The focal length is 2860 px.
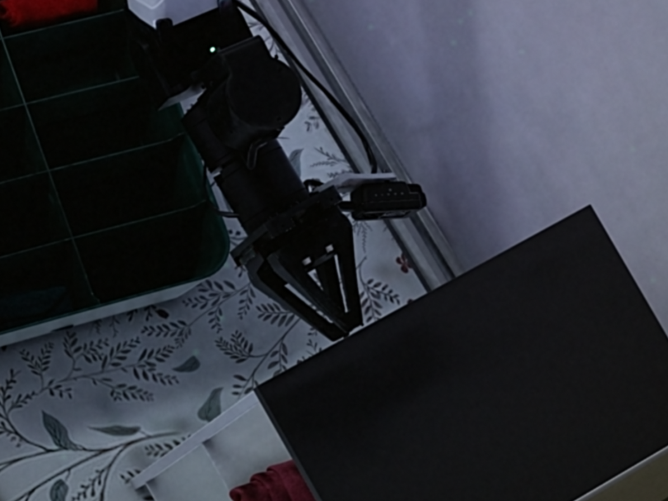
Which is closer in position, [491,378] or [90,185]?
[491,378]

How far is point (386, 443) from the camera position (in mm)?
1966

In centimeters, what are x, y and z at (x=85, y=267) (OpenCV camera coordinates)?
(-20.3, 1.4, 234.0)

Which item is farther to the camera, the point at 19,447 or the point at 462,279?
the point at 19,447

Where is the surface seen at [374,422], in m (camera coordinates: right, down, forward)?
(0.028, 0.118, 1.967)

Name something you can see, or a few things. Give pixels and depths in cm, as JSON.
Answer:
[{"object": "bright red rolled sock", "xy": [55, 0], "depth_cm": 236.2}]

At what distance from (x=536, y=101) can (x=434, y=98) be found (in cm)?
16.5

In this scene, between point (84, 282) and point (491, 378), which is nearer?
point (491, 378)

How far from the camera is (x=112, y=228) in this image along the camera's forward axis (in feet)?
7.503

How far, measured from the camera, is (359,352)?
1.977m

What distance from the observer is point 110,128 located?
7.830ft

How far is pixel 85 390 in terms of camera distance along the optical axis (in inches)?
90.85

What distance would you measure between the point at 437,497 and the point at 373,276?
467 millimetres

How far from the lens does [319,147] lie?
7.990 ft

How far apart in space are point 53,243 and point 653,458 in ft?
3.150

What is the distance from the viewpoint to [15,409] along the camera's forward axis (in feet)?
7.503

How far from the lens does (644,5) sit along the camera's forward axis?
6.761ft

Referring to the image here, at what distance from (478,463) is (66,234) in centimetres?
46.3
